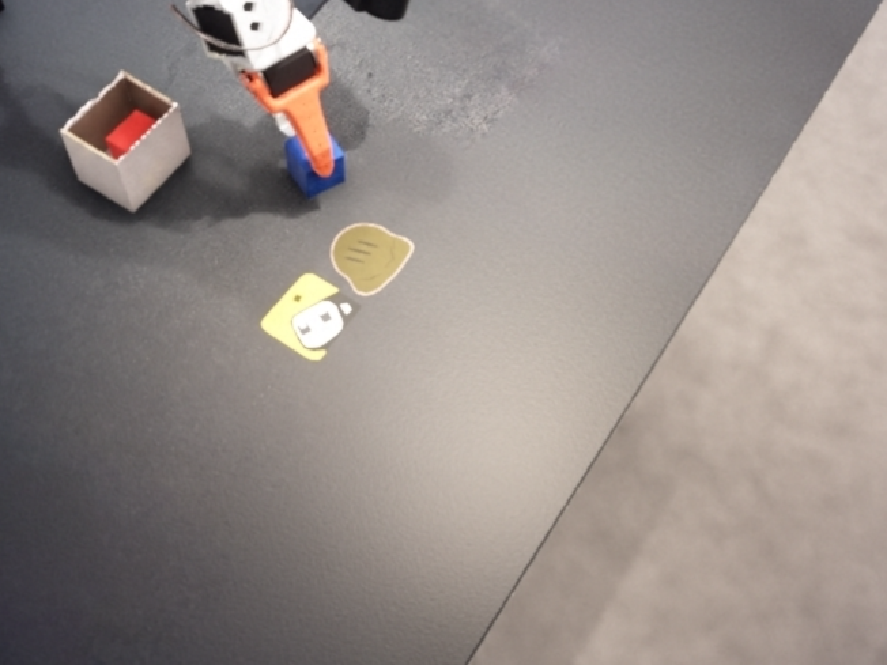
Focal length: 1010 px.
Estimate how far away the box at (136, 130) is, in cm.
68.7
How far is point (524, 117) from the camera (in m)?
0.705
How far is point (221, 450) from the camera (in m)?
0.578
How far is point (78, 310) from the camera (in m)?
0.625
